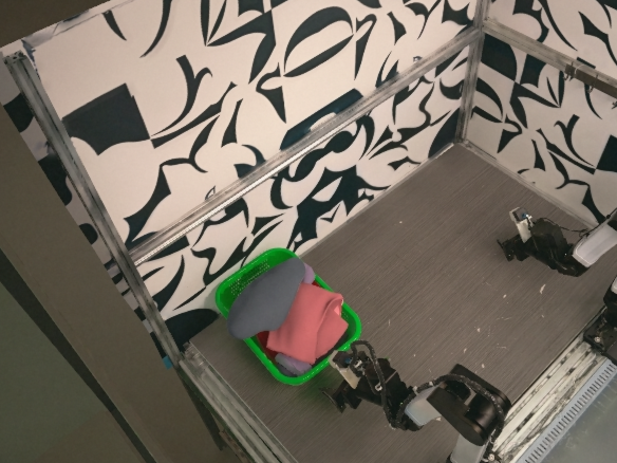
Range to the spot at 372,434?
(A) 1.49 m (B) 2.84 m
-> A
Need depth of the spot at 381,296 from the camera.
(A) 1.73 m (B) 3.52 m
-> A
How far from the camera would you say the spot at 494,360 is?
(A) 1.59 m (B) 1.00 m
-> A
Seen from the camera, which is farther off, the spot at 406,378 or the spot at 423,247?
(A) the spot at 406,378 (B) the spot at 423,247
-> B
Find the depth of the spot at 444,244.
(A) 0.85 m (B) 1.83 m
-> B
Could you estimate how far the spot at 568,310 is from the camera?
(A) 1.66 m (B) 3.01 m (C) 0.92 m
-> A
